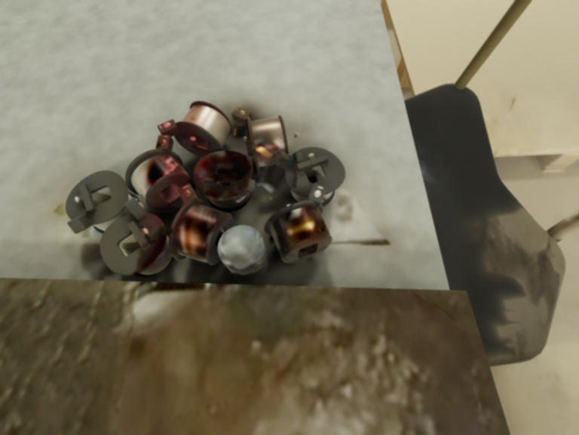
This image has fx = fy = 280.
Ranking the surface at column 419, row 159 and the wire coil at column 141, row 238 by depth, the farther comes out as the surface at column 419, row 159.
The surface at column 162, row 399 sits 12 cm from the camera.
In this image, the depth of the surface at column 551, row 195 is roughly 112 cm.
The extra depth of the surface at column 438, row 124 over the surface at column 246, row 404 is 41 cm.
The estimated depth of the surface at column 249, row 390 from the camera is 12 cm.
